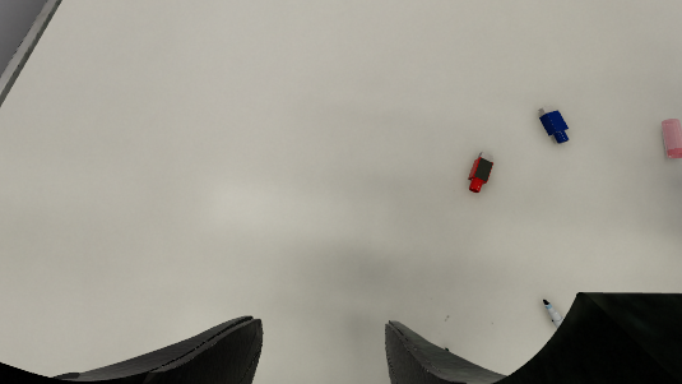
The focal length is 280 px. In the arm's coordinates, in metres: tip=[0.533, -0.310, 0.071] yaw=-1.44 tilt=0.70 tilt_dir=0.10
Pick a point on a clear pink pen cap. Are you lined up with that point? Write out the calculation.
Clear pink pen cap: pixel (671, 135)
Spot straight below the gripper: (326, 281)
Gap right in the picture ≈ 0.343 m
Gap up in the picture ≈ 0.133 m
Picture right, in the arm's axes = (cos(yaw), sin(yaw)) = (cos(-1.44), sin(-1.44)) = (0.130, -0.991)
Picture up, in the arm's axes = (-sin(yaw), cos(yaw)) = (0.991, 0.130)
Move = gap right · picture right + gap up · picture up = 0.343 · (0.130, -0.991) + 0.133 · (0.991, 0.130) = (0.176, -0.323) m
New position = tip + move = (0.533, -0.310) + (0.176, -0.323) = (0.709, -0.633) m
Length of the move = √(0.176² + (-0.323)²) = 0.368 m
Lined up (within 0.02 m)? 0.368 ≥ 0.02, so no
